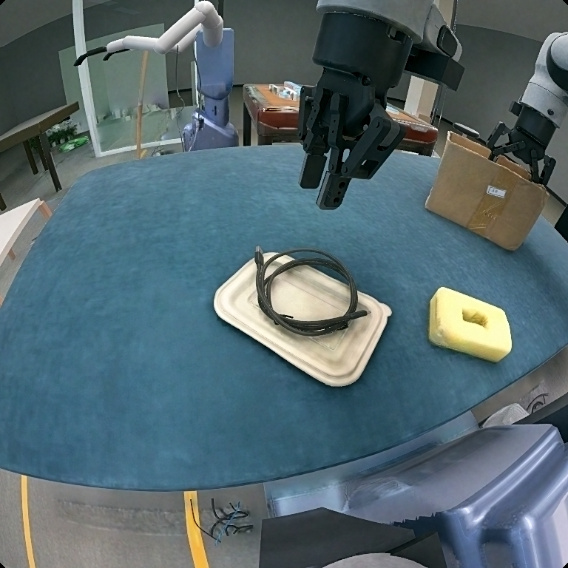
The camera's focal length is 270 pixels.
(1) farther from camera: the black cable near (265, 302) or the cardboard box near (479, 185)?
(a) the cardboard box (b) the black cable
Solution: (a) the cardboard box
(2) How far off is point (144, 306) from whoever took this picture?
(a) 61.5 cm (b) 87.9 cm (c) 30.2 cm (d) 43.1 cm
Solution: (c) 30.2 cm
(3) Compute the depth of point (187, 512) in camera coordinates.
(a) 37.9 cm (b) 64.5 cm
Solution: (b) 64.5 cm
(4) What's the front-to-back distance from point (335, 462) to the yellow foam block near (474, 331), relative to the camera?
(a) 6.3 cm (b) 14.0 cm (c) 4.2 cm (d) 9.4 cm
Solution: (a) 6.3 cm
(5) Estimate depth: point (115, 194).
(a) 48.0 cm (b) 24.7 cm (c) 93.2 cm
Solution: (a) 48.0 cm
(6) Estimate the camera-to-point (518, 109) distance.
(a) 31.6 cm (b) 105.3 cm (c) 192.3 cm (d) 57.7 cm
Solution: (a) 31.6 cm
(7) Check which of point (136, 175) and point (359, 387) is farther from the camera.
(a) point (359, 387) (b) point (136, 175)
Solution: (b) point (136, 175)
